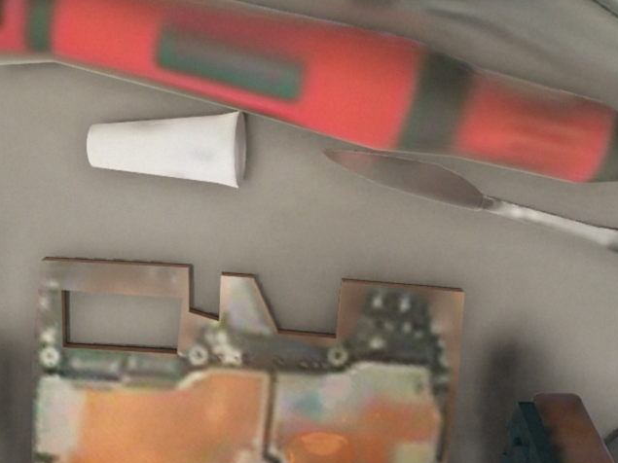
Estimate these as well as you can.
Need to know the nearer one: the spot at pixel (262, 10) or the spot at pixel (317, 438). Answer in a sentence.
It looks like the spot at pixel (262, 10) is nearer.
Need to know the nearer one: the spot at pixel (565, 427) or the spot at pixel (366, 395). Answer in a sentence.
It looks like the spot at pixel (565, 427) is nearer.
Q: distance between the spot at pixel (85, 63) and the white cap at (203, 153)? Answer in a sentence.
I'd say 0.020 m.
